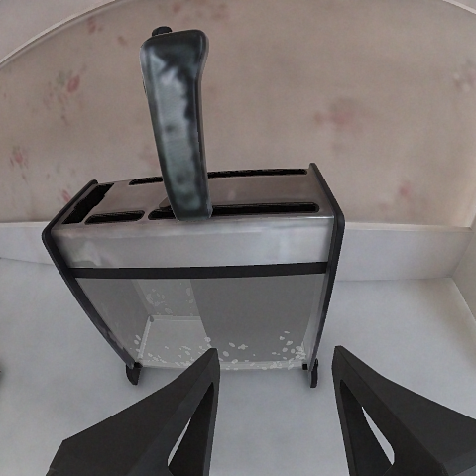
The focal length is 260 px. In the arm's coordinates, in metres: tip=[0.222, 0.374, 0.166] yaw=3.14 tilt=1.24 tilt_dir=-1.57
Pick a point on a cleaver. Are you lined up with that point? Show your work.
Cleaver: pixel (183, 64)
Where the gripper would land, going straight down: (275, 433)
Offset right in the image ≈ -0.039 m
Offset up in the image ≈ 0.069 m
Image right, in the arm's axes = (cos(yaw), sin(yaw)) = (cos(3.14), sin(3.14)) = (-1.000, 0.002)
Image up, in the arm's axes = (-sin(yaw), cos(yaw)) = (-0.002, -1.000)
Move = offset right · image right + offset up · image up = -0.039 · (-1.000, 0.002) + 0.069 · (-0.002, -1.000) = (0.039, -0.069) m
Target = tip + move = (0.222, 0.374) + (0.039, -0.069) = (0.261, 0.305) m
Length of the move = √(0.039² + (-0.069)²) = 0.079 m
Lined up (within 0.02 m)? 0.079 ≥ 0.02, so no
